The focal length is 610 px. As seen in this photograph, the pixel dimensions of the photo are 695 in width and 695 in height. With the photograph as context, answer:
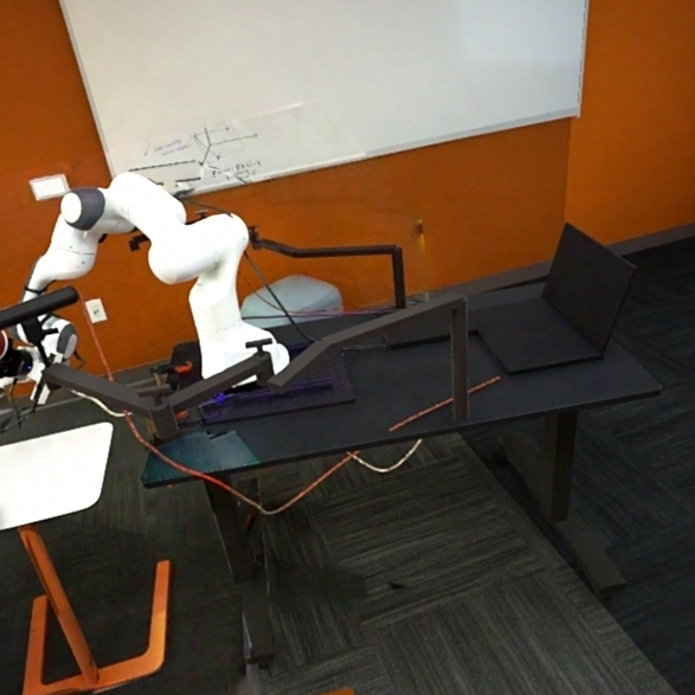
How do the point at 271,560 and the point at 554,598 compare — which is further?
the point at 271,560

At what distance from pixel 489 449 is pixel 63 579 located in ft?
5.419

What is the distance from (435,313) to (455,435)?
1.446 metres

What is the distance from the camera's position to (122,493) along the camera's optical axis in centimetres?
246.1

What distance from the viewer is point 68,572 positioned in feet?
7.013

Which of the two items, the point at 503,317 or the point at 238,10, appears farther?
the point at 238,10

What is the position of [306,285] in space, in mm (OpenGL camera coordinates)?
(-200, 298, -2917)

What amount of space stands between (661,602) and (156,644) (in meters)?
1.511

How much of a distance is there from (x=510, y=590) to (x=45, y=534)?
1710mm

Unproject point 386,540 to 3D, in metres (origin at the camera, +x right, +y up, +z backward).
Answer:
(0.135, -0.667, -2.113)

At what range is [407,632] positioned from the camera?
1.810 meters

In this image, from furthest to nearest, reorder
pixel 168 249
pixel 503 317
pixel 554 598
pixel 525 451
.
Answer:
pixel 525 451, pixel 554 598, pixel 503 317, pixel 168 249

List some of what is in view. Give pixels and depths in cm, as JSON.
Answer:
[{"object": "laptop", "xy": [580, 300], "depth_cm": 161.1}]

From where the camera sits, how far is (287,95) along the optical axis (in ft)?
9.040

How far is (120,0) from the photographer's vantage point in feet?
7.813

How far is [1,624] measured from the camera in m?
1.980

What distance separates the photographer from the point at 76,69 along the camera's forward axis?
245.1 cm

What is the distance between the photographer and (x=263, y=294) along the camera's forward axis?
9.501 ft
